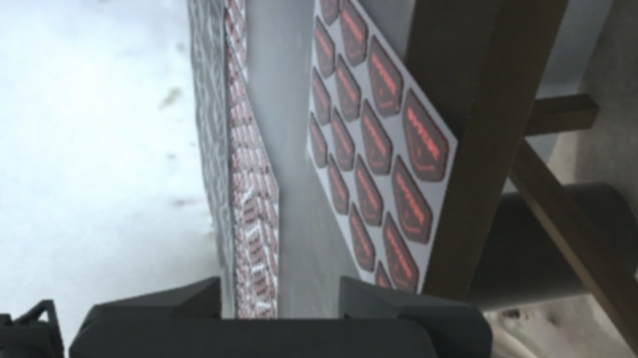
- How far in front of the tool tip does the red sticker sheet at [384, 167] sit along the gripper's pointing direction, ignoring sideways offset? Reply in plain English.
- That'd be 62 mm.
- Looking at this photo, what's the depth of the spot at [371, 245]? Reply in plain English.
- Estimated at 293 mm.
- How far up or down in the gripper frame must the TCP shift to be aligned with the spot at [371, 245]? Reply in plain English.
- Move the gripper 17 mm down.
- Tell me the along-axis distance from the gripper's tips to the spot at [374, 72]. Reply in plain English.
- Something like 72 mm.
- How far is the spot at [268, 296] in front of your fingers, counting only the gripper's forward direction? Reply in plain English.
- 383 mm in the pointing direction.
